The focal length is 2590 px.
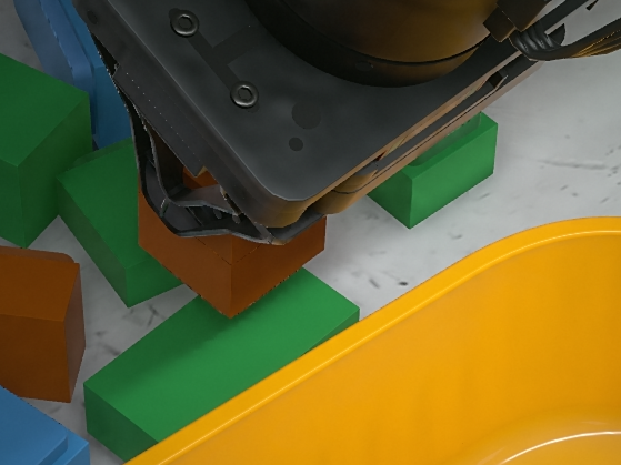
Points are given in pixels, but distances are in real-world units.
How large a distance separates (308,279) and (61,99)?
3.34 inches

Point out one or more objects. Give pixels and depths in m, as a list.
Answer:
- orange-brown toy brick [16,300]: 0.627 m

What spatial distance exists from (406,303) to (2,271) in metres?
0.110

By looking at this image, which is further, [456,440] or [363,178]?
[456,440]

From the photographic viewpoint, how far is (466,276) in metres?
0.588

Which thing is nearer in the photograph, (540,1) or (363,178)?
(540,1)

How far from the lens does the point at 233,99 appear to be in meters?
0.493

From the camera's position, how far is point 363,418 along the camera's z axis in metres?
0.591

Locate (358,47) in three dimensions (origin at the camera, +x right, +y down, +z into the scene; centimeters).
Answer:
(0.9, -3.5, 49.2)

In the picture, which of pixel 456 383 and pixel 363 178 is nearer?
pixel 363 178

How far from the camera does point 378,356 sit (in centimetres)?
58.1

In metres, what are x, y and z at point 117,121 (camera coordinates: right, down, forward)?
(-0.052, -0.030, 0.700)

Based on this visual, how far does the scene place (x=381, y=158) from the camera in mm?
515

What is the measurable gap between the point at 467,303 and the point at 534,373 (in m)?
0.039

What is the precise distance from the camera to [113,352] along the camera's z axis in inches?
25.91

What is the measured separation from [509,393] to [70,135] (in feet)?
0.455

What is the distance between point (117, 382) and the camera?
24.43 inches

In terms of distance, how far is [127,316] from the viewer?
66.6 centimetres
